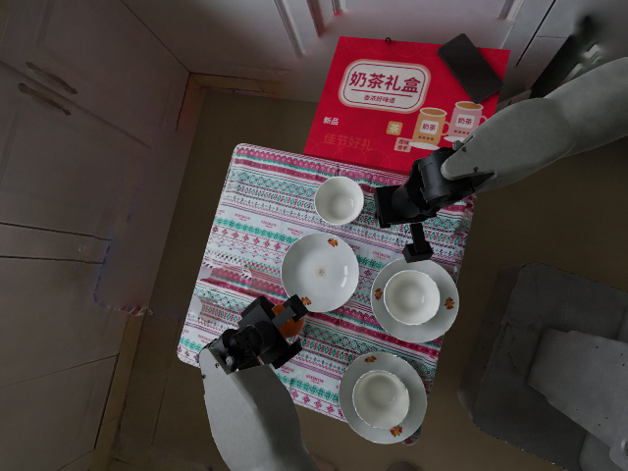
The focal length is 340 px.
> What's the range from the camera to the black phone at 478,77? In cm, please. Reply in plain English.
Its depth is about 78.2 cm.
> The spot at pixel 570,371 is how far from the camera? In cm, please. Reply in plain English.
Close to 77.0 cm.
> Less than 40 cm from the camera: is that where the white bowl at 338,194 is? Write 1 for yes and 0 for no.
0
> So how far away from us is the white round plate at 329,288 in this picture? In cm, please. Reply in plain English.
The depth is 77.8 cm.
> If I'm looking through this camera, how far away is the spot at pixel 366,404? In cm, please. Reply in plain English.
It's about 70.7 cm away.
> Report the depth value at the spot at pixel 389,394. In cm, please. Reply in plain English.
About 71.6 cm from the camera.
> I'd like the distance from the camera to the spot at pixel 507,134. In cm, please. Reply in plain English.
It's about 44.0 cm away.
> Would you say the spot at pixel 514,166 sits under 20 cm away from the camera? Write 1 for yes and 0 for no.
0
